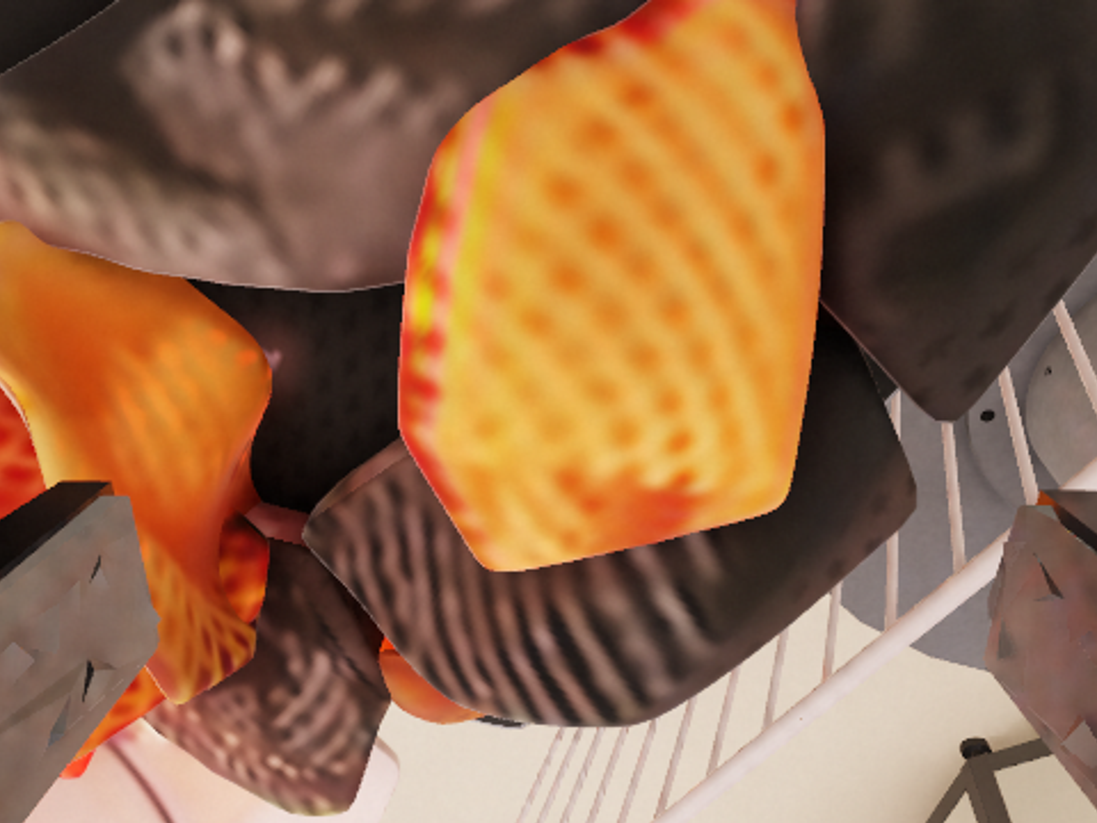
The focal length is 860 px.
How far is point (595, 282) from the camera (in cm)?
12.0
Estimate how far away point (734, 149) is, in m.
0.117
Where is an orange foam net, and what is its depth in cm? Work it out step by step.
Position in the image: (631, 172)
Endpoints: (611, 25), (611, 550)
Size in the image = 550 - 25 = 525 px
Physical size ≈ 7.9 cm
Depth = focal length × physical size / size in the image = 860 × 7.9 / 525 = 12.9 cm
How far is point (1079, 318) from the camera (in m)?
0.509
